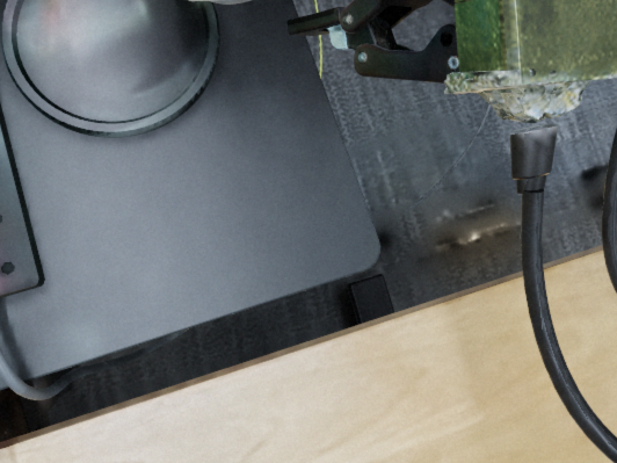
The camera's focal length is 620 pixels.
The estimated depth of the spot at pixel (528, 91) from the camera is 14.2 cm.
The depth at the spot at pixel (280, 318) is 108.9 cm.
The z-distance from the camera to the spot at pixel (187, 393) is 34.9 cm.
